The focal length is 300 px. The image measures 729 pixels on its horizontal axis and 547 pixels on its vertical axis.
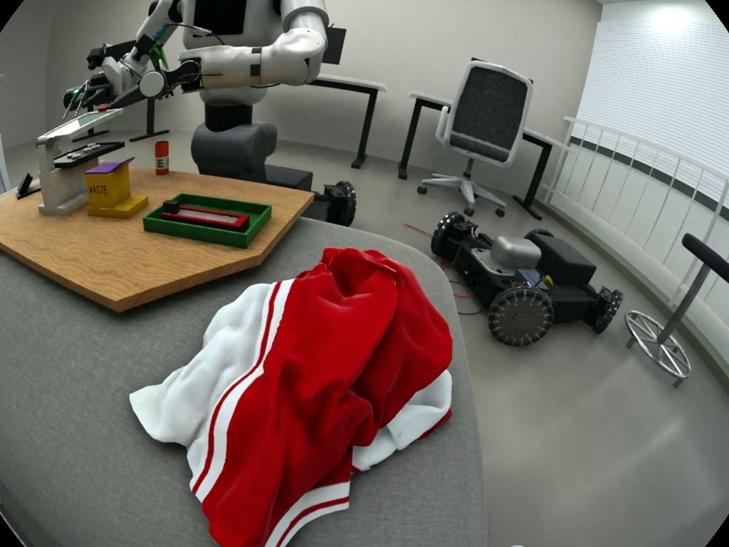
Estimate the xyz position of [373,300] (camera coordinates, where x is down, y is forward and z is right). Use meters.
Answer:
(0.015, 0.173, 0.005)

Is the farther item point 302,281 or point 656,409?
point 656,409

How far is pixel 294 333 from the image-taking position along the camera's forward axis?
0.519 ft

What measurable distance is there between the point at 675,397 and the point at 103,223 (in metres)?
1.793

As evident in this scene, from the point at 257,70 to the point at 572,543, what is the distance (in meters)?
1.046

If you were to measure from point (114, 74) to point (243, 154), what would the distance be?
0.356 metres

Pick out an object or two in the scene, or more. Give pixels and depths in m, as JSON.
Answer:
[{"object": "red-orange cylinder", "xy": [159, 154], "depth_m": 0.404}, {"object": "magnifier stand", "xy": [58, 197], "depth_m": 0.246}, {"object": "waste bin", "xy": [105, 178], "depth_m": 0.251}]

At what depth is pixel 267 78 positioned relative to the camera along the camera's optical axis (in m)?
0.383

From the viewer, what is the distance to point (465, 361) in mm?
311

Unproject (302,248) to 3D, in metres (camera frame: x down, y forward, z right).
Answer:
(-0.031, 0.362, -0.075)

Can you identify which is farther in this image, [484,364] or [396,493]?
[484,364]

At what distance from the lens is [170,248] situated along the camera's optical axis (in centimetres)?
25.3

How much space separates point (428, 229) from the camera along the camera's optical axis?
152.6 centimetres

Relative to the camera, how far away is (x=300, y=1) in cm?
37.5

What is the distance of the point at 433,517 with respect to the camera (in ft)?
0.482

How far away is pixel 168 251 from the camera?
0.247m

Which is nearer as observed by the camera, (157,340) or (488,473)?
(157,340)

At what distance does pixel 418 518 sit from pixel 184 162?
2.399 metres
